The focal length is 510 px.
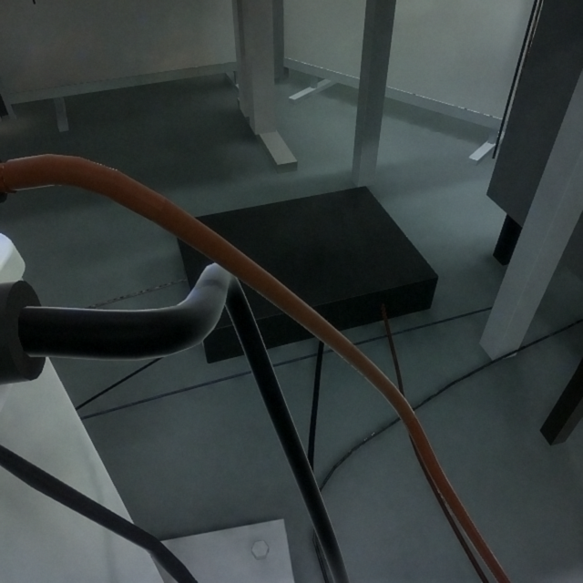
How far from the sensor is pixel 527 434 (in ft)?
2.81

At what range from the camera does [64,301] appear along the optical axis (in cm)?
109.8

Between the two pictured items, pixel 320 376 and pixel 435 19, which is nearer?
pixel 320 376

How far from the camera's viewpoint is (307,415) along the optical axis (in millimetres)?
885

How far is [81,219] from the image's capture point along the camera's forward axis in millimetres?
1320

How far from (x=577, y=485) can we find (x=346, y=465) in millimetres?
358

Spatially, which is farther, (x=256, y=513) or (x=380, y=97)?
(x=380, y=97)

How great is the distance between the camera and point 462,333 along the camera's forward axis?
102.2 centimetres

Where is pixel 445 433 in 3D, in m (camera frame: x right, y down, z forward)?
(0.261, 0.240, 0.859)

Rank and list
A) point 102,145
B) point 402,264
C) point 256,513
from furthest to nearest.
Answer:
point 102,145 > point 402,264 > point 256,513

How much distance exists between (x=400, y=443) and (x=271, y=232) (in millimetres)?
523

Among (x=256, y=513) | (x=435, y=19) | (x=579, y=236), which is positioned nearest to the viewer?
(x=256, y=513)

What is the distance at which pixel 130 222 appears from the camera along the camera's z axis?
1307 millimetres

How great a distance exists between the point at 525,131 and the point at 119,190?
39.78 inches

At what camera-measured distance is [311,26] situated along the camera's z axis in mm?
1745

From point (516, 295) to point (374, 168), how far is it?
2.136ft

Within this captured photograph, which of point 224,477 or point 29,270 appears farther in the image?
point 29,270

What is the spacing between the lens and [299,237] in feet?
3.64

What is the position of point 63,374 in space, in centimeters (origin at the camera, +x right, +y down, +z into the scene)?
(-42.8, 15.7, 95.3)

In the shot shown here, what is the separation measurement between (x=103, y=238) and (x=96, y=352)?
4.071 ft

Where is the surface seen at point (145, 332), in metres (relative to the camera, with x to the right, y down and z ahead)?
(-0.030, 0.008, 0.105)

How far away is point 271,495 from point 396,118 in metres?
1.37

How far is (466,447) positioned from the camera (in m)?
0.84
